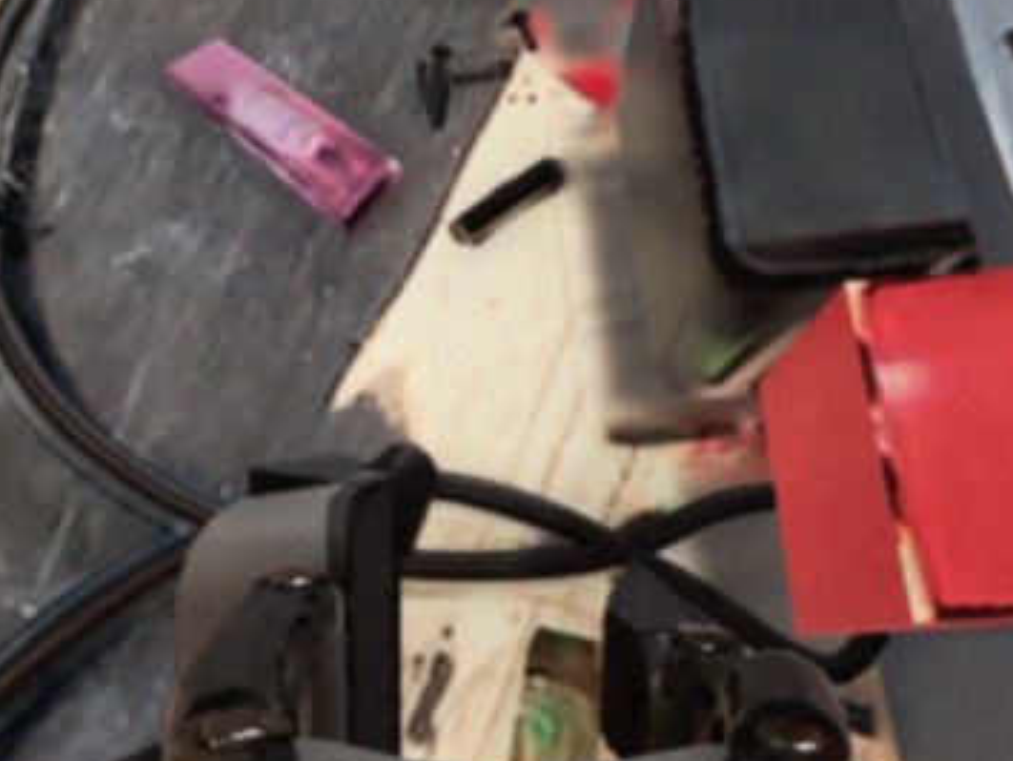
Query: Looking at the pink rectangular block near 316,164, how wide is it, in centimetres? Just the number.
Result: 1.9
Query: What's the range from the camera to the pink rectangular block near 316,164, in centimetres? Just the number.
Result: 22.8
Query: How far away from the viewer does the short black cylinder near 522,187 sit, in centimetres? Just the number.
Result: 23.2
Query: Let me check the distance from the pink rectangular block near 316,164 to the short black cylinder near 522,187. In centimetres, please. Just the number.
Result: 5.2
